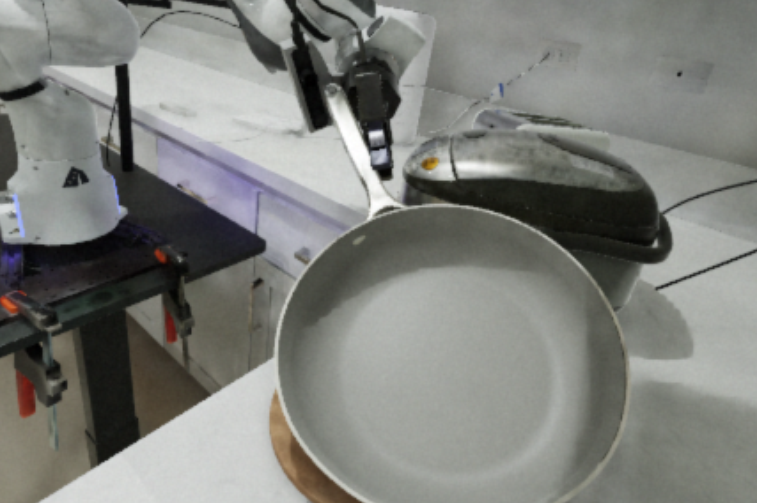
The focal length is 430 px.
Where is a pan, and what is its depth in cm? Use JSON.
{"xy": [389, 399], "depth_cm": 35.4}
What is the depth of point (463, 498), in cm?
29.9
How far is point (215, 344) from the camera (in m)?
1.28
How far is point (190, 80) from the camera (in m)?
1.70
